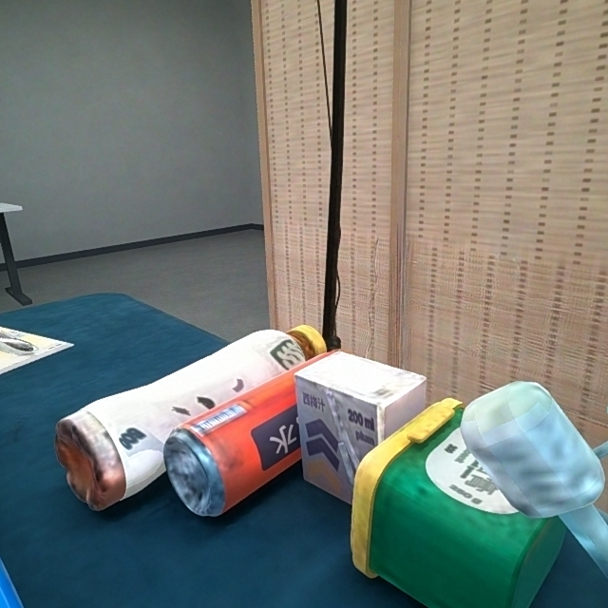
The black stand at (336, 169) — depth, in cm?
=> About 69.6 cm.
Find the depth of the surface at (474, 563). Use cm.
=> About 18.9 cm.
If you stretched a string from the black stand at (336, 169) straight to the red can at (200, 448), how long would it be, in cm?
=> About 52.1 cm.
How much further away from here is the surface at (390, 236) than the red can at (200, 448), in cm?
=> About 81.8 cm.
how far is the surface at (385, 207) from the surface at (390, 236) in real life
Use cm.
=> About 6.5 cm.
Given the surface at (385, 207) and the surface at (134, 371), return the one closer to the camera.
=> The surface at (134, 371).
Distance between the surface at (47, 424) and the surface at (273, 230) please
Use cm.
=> About 106.5 cm.
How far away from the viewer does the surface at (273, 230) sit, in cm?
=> About 141.0 cm.
